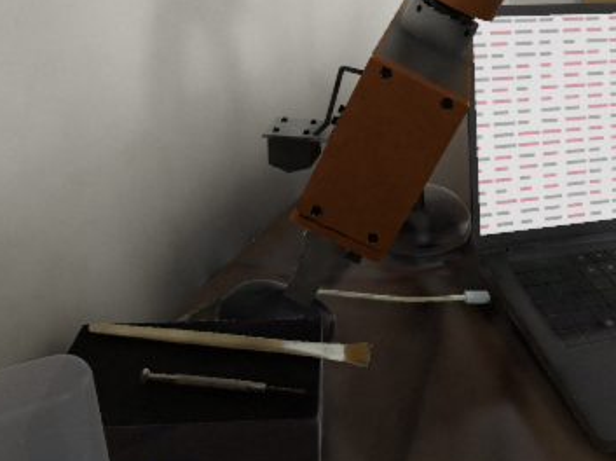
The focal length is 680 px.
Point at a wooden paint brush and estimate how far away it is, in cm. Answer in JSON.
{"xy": [316, 350], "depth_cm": 40.4}
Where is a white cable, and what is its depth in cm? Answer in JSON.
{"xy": [484, 299], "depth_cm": 56.3}
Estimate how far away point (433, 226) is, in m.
0.641
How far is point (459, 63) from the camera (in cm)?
31.5
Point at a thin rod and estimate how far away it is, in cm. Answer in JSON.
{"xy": [145, 374], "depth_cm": 38.1}
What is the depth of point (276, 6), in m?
0.628
